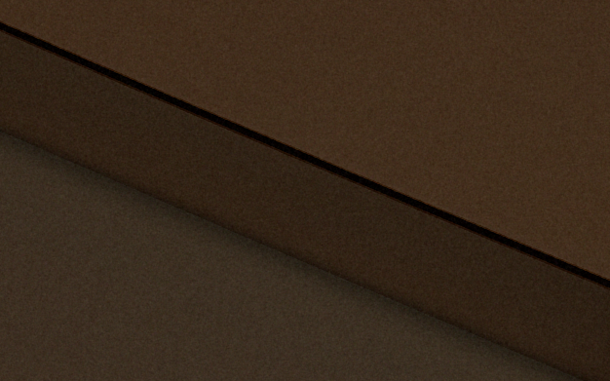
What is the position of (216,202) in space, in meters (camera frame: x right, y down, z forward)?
(-0.015, 0.002, 0.691)

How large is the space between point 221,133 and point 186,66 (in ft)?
0.041

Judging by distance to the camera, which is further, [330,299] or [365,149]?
[330,299]

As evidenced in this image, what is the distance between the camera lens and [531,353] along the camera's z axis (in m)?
0.694

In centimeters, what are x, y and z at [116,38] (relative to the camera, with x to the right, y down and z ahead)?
(-3.1, -2.5, 66.0)

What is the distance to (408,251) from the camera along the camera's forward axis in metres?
0.673

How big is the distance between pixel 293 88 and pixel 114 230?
0.056 metres

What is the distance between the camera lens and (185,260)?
0.700m

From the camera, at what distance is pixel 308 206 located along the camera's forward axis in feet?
2.208

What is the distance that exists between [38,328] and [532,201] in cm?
9.5

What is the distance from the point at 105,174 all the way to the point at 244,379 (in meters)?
0.044

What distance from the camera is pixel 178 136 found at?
669 millimetres

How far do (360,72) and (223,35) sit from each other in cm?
2.3

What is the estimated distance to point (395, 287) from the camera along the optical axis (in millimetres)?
692

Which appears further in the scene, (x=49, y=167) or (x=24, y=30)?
(x=49, y=167)

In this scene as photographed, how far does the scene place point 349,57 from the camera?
0.667 meters

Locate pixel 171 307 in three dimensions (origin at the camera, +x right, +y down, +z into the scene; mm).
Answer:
(-23, 20, 697)

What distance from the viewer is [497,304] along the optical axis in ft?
2.225

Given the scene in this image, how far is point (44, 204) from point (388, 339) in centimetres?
6.5

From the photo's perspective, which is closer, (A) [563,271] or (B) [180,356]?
(A) [563,271]

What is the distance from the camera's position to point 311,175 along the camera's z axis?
659 millimetres
